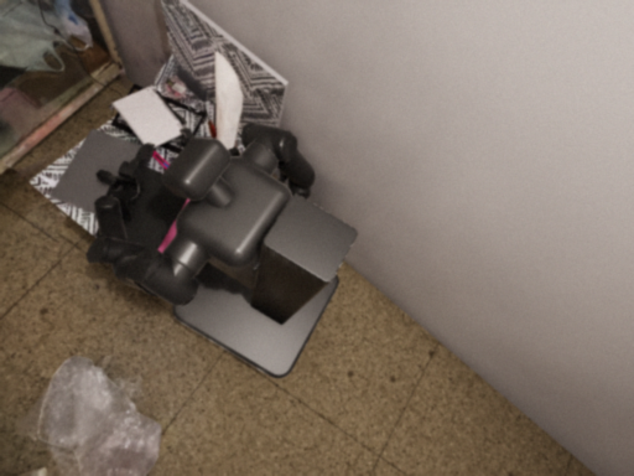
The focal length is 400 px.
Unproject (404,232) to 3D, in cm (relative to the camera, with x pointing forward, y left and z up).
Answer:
(165.7, -36.5, 2.3)

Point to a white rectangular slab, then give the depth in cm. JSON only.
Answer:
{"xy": [152, 123], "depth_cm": 159.5}

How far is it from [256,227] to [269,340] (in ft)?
3.188

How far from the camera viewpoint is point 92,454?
1.708 meters

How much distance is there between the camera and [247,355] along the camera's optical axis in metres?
1.763

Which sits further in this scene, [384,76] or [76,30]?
[76,30]

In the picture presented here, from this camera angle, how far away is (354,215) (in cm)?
183.1

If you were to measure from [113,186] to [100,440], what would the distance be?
1133 mm

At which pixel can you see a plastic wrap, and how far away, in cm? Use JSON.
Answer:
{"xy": [82, 422], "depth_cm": 177.9}

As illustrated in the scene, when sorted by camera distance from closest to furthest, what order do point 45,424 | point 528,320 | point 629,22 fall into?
1. point 629,22
2. point 528,320
3. point 45,424

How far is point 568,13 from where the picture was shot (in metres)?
0.717

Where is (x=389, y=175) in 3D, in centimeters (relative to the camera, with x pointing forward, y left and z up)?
(143.2, -26.2, 22.6)

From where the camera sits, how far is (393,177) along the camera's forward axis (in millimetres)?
1428

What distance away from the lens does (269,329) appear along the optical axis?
1.814m

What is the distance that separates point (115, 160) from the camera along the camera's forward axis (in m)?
1.573

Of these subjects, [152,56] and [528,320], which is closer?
[528,320]

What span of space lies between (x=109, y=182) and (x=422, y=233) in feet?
3.936

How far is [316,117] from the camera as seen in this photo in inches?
57.53

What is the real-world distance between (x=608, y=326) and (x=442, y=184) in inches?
27.38
